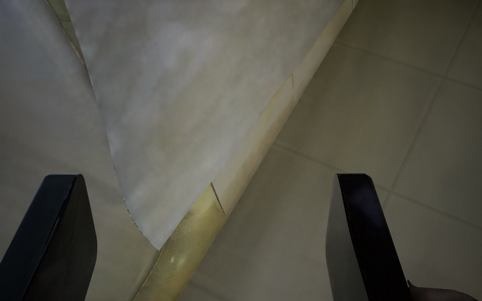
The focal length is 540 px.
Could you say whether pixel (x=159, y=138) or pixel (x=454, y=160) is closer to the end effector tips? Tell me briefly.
Should be pixel (x=159, y=138).
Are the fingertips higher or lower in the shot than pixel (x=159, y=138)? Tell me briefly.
In the shot, the fingertips appear lower than pixel (x=159, y=138).
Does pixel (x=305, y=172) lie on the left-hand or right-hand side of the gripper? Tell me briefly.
Right, no doubt.
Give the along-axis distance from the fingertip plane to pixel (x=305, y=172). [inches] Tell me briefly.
Approx. 9.4 inches.
